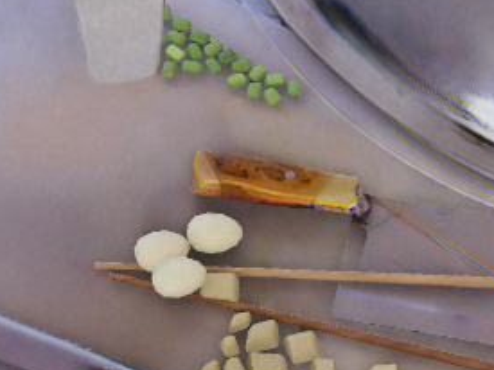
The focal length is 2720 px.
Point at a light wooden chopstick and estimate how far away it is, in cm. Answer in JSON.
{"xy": [361, 277], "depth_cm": 157.5}
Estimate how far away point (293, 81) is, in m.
1.663
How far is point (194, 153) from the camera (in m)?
1.627
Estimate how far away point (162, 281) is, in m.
1.551
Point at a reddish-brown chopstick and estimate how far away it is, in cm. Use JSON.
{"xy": [489, 369], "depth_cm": 154.8}
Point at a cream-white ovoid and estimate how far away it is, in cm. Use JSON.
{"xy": [176, 281], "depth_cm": 155.1}
